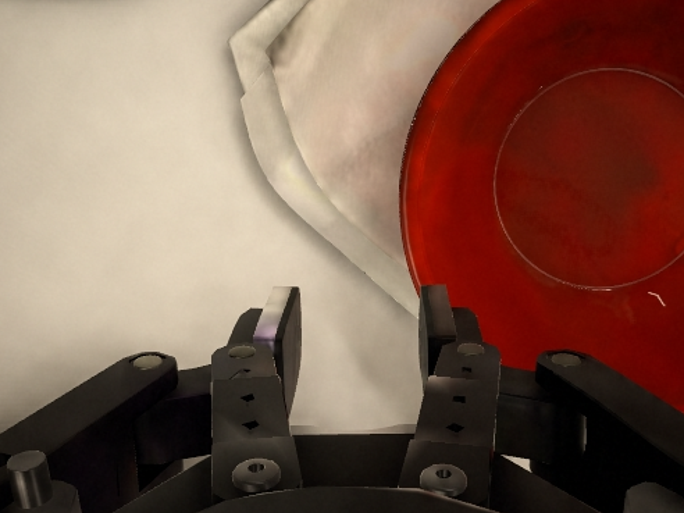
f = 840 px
Input: How far into the scene is the spot at pixel <366, 384>, counting from the camera?
A. 14.3 in
B. 9.9 in
C. 6.9 in
D. 20.7 in
Output: A. 14.3 in
Input: How far into the scene is the spot at pixel <157, 243>, counting from the camera?
A. 22.2 in
B. 8.8 in
C. 14.0 in
D. 35.3 in
Output: C. 14.0 in
Input: How far into the scene is the spot at pixel <420, 66>, counting from the camera?
A. 2.7 in
B. 5.8 in
C. 12.5 in
D. 1.2 in
Output: C. 12.5 in
